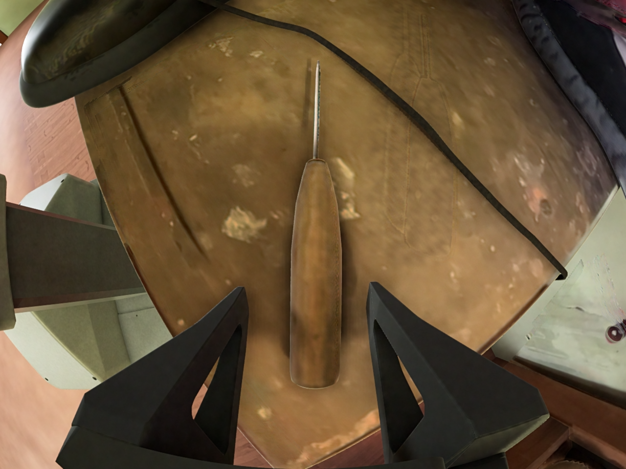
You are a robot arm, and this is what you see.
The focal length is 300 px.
How far away from the viewer does the awl near <311, 363> sit, in centimeters? Answer in JSON.
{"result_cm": 10.5}
Distance of the black shoelace near <289, 27> relative to the awl near <311, 363>, in centimeters? Answer in JSON.
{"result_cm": 17.1}
Tell me the depth offset from the spot at pixel <255, 447> to the black shoelace near <289, 27>. In centimeters, please. Answer in JSON.
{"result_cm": 2.0}
What distance is the spot at pixel <93, 110> from the camera at, in centimeters? Answer in JSON.
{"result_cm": 13.8}
I'd like to know the distance between the spot at pixel <611, 160> and the spot at pixel <93, 110>. In centimeters, please. Answer in JSON.
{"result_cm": 35.5}
For this image, determine the depth of the spot at pixel <611, 160>. In centimeters, please. Answer in JSON.
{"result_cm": 13.2}
How far apart are the spot at pixel <479, 171> and the spot at pixel <209, 421> in real space, point to point, in centimeters? Answer in JSON.
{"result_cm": 16.4}
i need the depth for the spot at pixel <327, 304>
In centimeters, please. Answer in JSON.
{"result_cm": 10.8}
